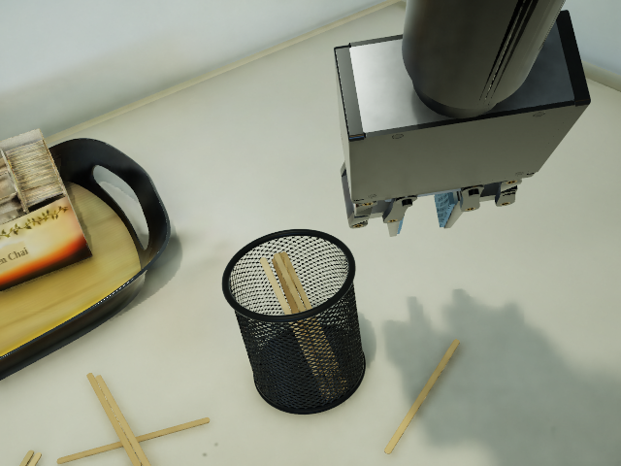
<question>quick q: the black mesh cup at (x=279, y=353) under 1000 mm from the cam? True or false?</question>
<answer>True.</answer>
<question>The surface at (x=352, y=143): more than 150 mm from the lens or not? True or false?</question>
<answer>True.</answer>
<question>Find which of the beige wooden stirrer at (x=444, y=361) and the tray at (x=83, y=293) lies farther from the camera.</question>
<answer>The tray is more distant.</answer>
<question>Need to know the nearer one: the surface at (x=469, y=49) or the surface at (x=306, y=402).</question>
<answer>The surface at (x=469, y=49) sits closer.</answer>
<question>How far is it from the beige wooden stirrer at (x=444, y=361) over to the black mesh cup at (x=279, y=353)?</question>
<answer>About 130 mm.</answer>
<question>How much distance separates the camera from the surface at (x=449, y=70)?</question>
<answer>It's 232 mm away.</answer>
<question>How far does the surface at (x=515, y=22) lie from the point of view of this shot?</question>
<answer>Maybe 200 mm.</answer>
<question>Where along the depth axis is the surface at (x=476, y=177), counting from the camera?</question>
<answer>Approximately 352 mm.</answer>
